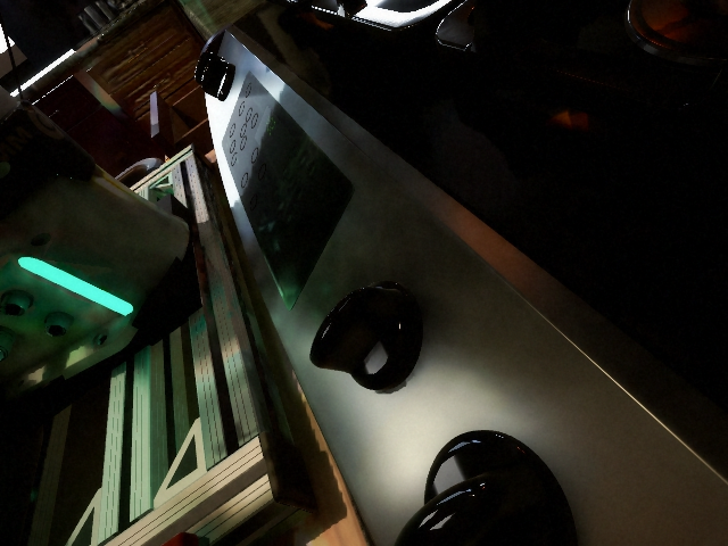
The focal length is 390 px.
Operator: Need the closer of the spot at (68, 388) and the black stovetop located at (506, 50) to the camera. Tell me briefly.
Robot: The black stovetop located at (506, 50) is nearer.
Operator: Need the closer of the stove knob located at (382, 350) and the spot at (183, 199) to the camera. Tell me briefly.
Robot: The stove knob located at (382, 350) is nearer.
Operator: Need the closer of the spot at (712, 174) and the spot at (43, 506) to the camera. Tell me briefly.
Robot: The spot at (712, 174) is nearer.
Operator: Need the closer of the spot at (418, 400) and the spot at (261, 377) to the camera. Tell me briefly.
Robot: The spot at (418, 400) is nearer.
